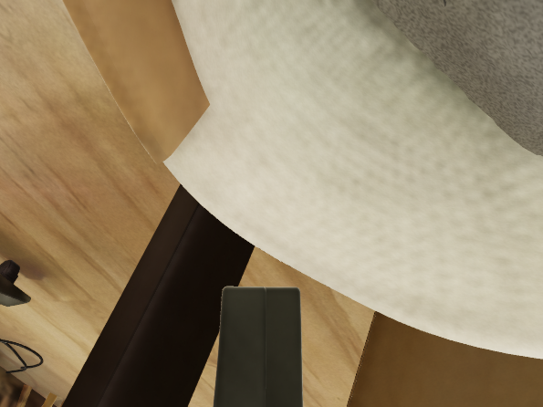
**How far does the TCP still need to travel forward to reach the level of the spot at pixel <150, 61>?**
About 6.7 in, forward only.

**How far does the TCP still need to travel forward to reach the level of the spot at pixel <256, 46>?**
About 9.4 in, forward only.

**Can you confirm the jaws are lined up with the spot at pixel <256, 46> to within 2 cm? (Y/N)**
N

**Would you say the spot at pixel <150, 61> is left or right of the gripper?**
My answer: left.

